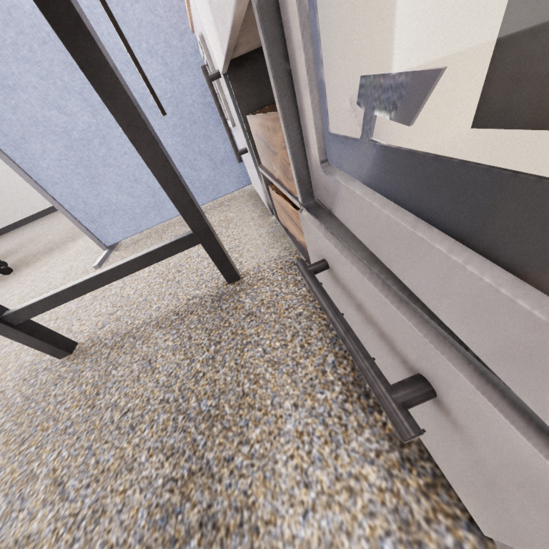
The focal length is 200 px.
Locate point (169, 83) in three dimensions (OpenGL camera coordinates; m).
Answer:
(-0.374, 0.678, -0.692)

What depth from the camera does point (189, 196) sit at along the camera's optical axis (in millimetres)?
359

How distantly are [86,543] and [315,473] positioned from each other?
0.960 ft

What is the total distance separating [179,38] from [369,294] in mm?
1000

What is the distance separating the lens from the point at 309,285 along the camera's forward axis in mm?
236

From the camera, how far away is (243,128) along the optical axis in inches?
19.21

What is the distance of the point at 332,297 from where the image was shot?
303 millimetres

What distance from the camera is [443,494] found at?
18.3 centimetres

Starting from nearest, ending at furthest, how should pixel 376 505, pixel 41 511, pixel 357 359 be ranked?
1. pixel 357 359
2. pixel 376 505
3. pixel 41 511

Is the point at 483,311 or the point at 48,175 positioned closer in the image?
the point at 483,311

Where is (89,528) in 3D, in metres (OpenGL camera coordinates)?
(-0.232, -0.319, -0.245)

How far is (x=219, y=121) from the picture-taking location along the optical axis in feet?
2.59

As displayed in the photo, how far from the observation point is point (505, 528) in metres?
0.12

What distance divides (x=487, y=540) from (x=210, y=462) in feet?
0.90

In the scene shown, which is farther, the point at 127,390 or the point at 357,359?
the point at 127,390

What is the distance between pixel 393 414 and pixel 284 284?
327mm

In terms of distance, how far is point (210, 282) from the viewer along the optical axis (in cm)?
53.7

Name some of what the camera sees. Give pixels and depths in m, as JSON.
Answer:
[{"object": "oven door", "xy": [442, 390], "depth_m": 0.123}, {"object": "light grey door", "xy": [221, 94], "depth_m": 0.519}]
